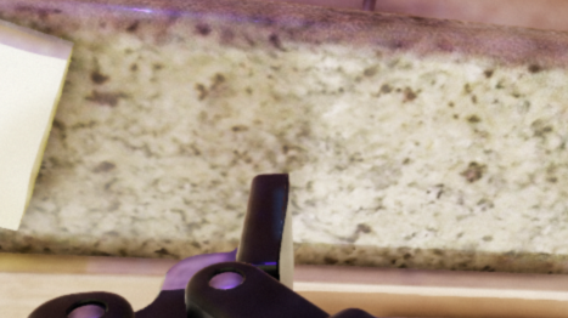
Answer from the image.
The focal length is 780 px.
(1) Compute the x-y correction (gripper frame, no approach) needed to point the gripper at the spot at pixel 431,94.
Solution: The gripper should go 0.018 m right and 0.063 m down.
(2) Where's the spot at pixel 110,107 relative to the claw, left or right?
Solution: Should be left.
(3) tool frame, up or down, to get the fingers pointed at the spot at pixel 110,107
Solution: Go down.
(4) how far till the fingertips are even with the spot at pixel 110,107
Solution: About 0.234 m, forward only.
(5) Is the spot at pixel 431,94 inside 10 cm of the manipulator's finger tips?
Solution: no
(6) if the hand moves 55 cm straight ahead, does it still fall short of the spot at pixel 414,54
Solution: no
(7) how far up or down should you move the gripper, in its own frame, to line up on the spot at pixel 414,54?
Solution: Move the gripper 0.038 m down.
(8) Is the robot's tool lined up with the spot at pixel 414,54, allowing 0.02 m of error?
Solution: no
